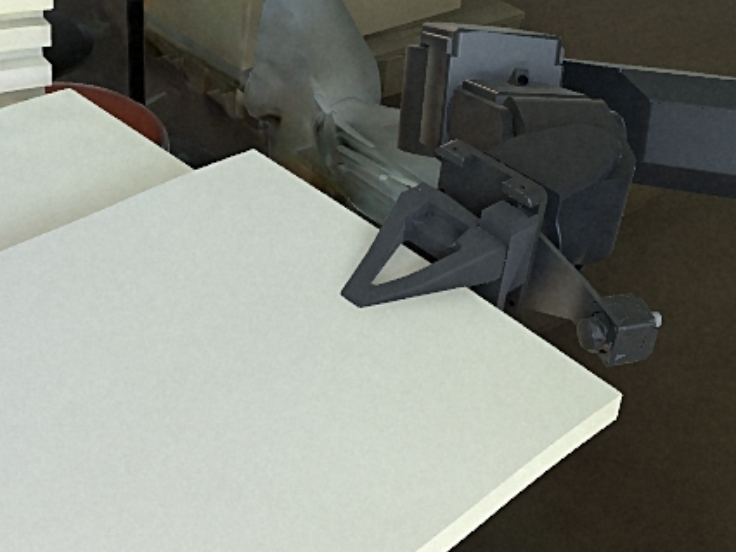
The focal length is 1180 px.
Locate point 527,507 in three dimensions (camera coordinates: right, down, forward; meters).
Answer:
(0.277, 0.404, 2.066)

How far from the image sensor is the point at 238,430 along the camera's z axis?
49.2 centimetres

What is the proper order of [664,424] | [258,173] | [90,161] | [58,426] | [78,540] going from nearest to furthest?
[78,540], [58,426], [258,173], [90,161], [664,424]

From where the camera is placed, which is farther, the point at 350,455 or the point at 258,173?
the point at 258,173

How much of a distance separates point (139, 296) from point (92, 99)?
1.468 meters

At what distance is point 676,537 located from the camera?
204.7 cm

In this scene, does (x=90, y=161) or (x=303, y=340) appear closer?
(x=303, y=340)

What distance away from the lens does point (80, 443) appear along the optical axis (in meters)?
0.477

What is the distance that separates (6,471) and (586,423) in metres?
0.244

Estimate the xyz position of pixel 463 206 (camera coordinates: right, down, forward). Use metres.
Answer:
(0.050, -0.037, 0.626)

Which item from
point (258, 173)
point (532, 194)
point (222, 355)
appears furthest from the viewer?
point (258, 173)

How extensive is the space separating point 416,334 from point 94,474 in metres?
0.165

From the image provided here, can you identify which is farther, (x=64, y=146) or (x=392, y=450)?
(x=64, y=146)

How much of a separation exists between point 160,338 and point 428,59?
1.468ft

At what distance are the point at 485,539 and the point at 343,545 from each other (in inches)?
63.03

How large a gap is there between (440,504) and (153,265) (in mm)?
195

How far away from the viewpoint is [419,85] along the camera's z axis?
0.942m

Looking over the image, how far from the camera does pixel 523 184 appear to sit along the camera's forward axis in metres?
0.588

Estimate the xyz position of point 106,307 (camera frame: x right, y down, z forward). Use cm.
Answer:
(-12.2, 1.5, 54.7)

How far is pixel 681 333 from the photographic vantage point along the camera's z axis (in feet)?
8.255

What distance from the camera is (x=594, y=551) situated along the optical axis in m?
2.003

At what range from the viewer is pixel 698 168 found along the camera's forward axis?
85.2 centimetres

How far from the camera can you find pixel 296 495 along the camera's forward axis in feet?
1.530
